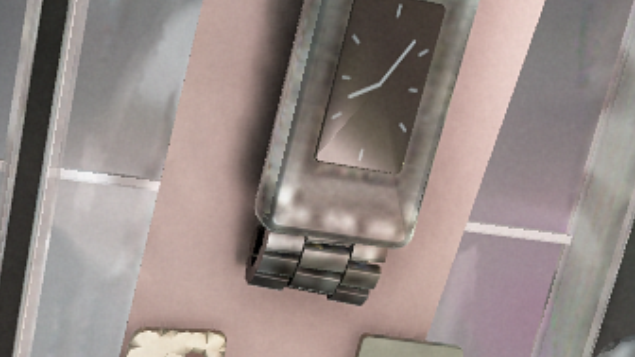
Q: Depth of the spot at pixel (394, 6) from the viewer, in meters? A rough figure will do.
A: Roughly 0.14 meters.
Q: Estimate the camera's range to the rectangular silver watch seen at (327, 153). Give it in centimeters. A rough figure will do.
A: It's about 15 centimeters away.
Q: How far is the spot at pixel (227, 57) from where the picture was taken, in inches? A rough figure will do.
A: Estimated at 6 inches.
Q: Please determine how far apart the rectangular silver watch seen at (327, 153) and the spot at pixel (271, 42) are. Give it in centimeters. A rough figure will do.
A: 2 centimeters
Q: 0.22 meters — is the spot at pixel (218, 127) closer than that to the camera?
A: yes
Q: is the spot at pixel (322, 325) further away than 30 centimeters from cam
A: no
